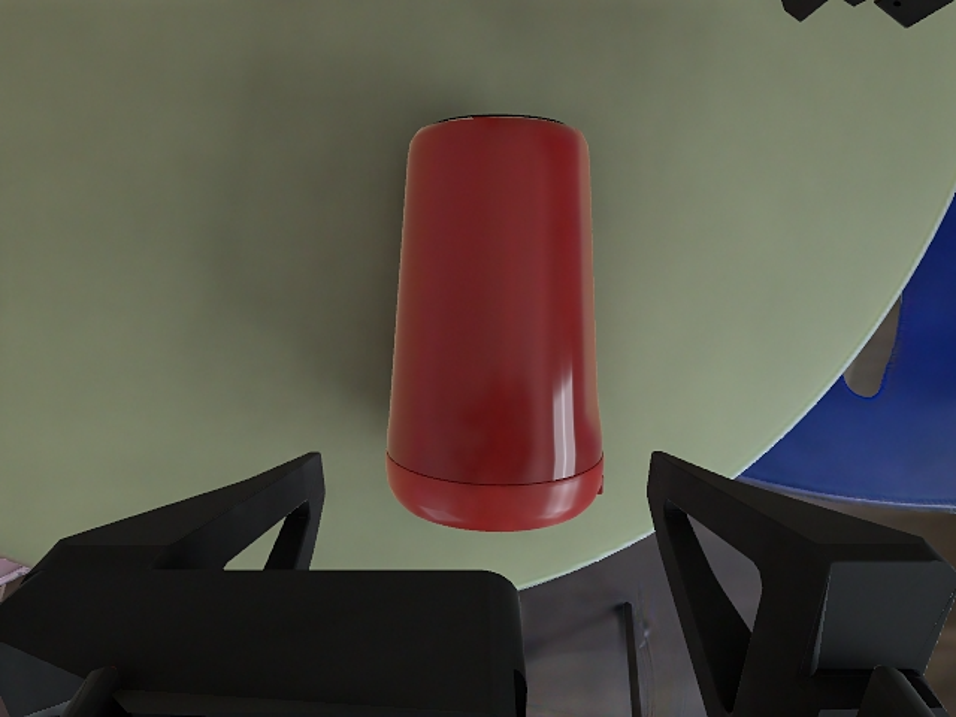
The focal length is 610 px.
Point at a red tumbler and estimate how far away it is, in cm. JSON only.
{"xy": [511, 314], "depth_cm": 19.9}
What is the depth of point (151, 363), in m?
0.254
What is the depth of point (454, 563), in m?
0.312
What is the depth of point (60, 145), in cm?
22.6
